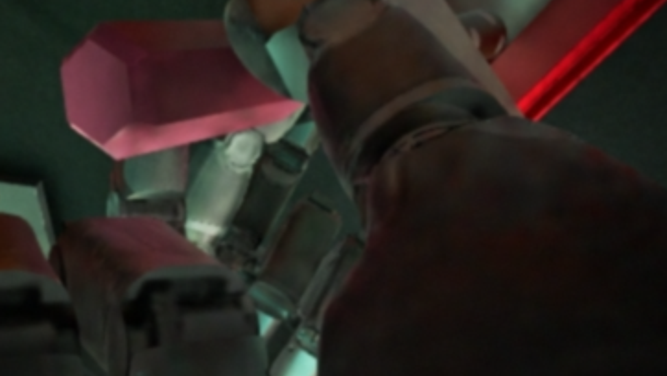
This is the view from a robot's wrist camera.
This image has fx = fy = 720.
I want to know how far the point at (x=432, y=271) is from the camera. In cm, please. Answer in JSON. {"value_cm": 6.2}
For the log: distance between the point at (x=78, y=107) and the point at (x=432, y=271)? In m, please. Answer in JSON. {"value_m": 0.078}
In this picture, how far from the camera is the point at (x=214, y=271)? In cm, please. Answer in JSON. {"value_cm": 7.8}
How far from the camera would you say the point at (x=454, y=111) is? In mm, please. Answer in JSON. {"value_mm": 89}
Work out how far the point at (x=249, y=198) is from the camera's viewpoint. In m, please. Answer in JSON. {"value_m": 0.279}
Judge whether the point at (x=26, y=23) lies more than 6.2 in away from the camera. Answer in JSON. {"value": true}
